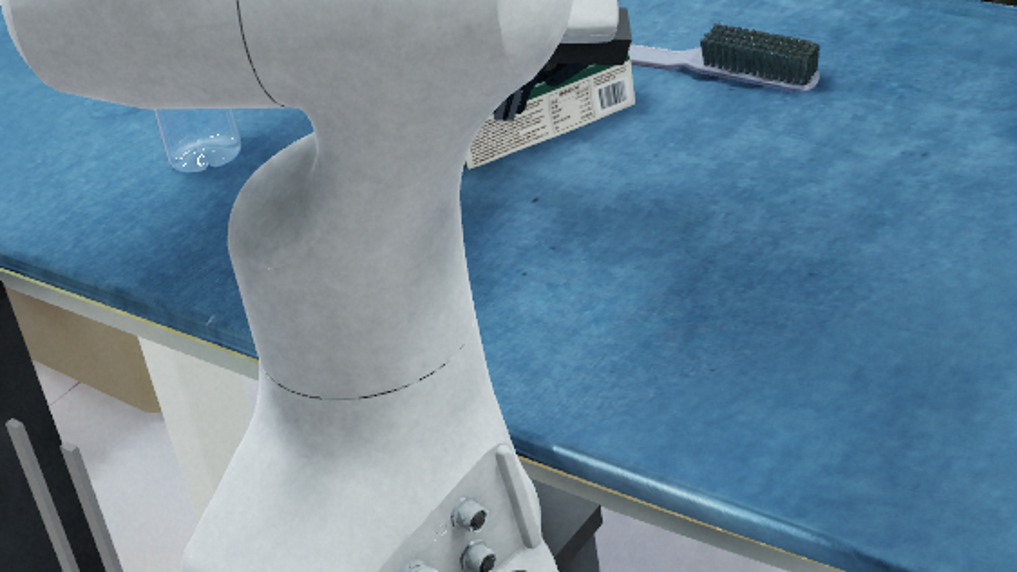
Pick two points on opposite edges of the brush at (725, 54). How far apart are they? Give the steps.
Real span ≈ 4.1 cm
Endpoints: (721, 77), (730, 27)
Apparent span = √((730 - 721)² + (77 - 27)²) = 51 px
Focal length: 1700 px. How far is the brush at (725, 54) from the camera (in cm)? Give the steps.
Depth = focal length · real span / apparent span = 1700 · 4.1 / 51 = 136.7 cm
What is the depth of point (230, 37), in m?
0.704
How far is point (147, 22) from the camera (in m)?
0.706
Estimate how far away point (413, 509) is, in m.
0.823
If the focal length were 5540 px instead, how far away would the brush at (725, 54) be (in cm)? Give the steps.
Depth = focal length · real span / apparent span = 5540 · 4.1 / 51 = 445.4 cm
